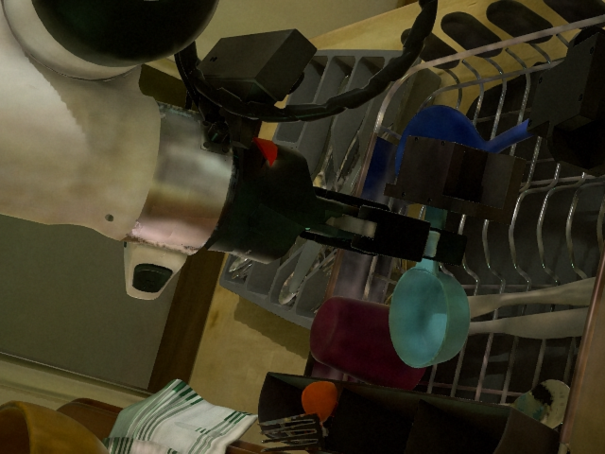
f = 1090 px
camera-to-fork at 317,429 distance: 79.1cm
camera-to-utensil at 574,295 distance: 79.8cm
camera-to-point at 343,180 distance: 122.7cm
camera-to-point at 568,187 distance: 83.5cm
